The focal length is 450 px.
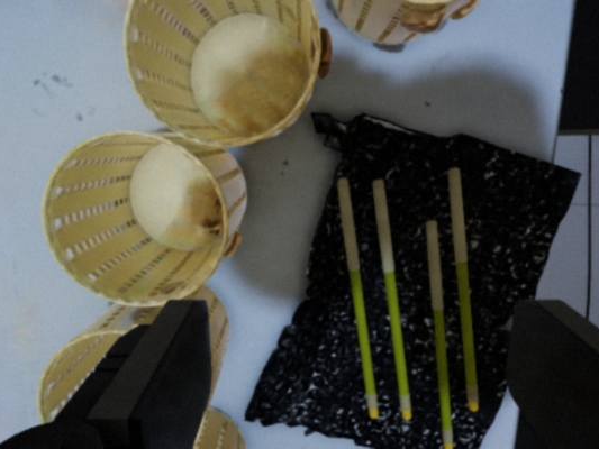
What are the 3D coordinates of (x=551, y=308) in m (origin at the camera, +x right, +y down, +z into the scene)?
(0.046, 0.015, 0.082)

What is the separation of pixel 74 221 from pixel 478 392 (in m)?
0.291

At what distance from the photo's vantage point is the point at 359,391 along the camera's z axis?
32.6cm

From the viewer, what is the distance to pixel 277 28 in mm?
279

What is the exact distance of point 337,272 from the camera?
308 millimetres

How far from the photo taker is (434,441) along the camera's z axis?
33.4 cm

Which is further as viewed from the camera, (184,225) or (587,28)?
(587,28)

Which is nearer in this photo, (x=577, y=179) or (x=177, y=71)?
(x=177, y=71)

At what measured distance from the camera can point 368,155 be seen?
29.1 cm

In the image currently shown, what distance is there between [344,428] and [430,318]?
105 millimetres

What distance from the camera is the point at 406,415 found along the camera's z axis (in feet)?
1.059

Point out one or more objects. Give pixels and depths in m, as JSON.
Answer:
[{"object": "long thin stick", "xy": [434, 238], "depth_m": 0.300}, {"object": "black speckled sheet", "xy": [302, 376], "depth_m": 0.323}, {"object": "yellow basket", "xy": [257, 100], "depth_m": 0.287}]

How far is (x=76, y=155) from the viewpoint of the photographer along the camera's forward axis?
204mm

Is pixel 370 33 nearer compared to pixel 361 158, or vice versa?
pixel 370 33

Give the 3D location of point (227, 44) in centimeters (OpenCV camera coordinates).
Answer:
(-4.5, -11.3, 28.1)

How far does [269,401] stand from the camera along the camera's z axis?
0.325 meters

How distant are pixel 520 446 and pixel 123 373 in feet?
1.850

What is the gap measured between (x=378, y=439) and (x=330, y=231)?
0.535ft
